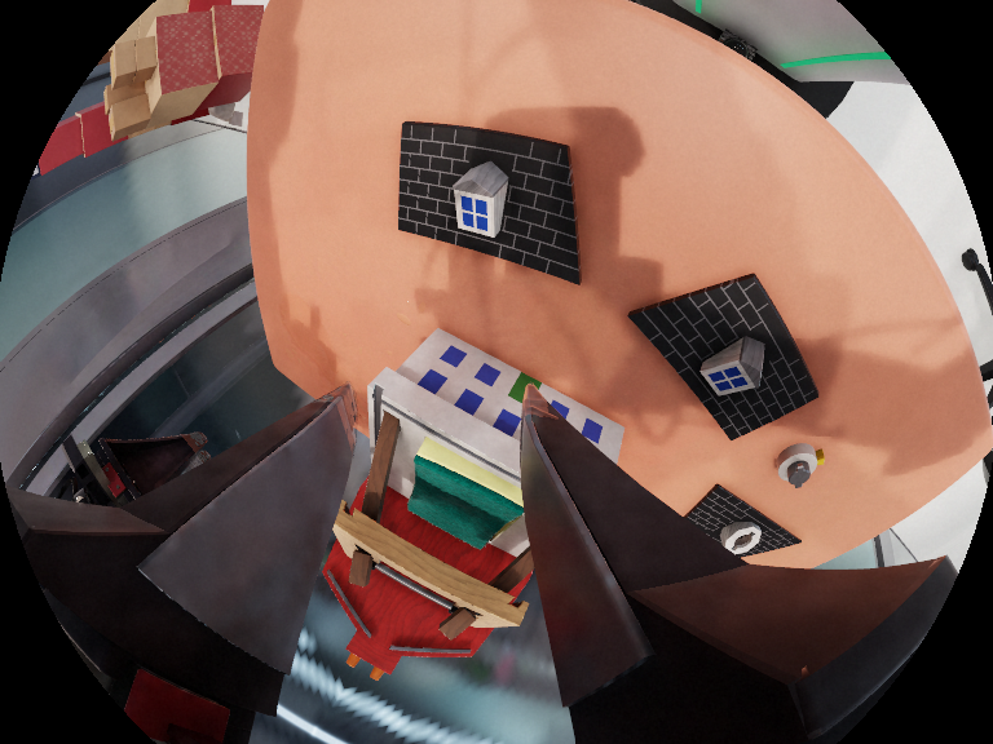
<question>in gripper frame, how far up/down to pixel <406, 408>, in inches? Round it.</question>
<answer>2 in down.</answer>
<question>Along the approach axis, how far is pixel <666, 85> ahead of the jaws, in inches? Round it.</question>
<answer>3 in.</answer>
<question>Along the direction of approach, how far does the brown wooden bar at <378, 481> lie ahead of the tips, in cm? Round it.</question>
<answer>6 cm.</answer>
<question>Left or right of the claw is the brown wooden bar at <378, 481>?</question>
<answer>Left.</answer>
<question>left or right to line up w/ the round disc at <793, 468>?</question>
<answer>Right.</answer>
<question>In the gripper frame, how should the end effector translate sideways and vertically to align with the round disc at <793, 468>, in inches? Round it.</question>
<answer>9 in to the right, 4 in down.</answer>
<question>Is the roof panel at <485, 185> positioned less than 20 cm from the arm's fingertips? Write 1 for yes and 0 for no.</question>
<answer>1</answer>
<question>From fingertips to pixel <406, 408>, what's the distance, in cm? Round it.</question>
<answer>11 cm.</answer>
